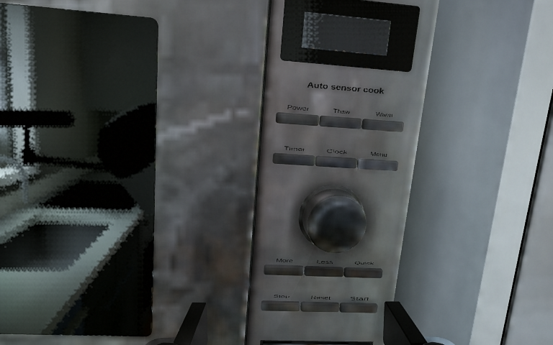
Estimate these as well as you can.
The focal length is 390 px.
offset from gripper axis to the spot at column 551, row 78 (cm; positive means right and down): 12.9, -11.6
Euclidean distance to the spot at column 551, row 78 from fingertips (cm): 17.4
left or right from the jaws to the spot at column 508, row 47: right
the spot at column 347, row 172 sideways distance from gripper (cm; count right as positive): 2.9
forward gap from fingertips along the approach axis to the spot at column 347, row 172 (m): 0.017
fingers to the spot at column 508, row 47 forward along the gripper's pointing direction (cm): 2.3
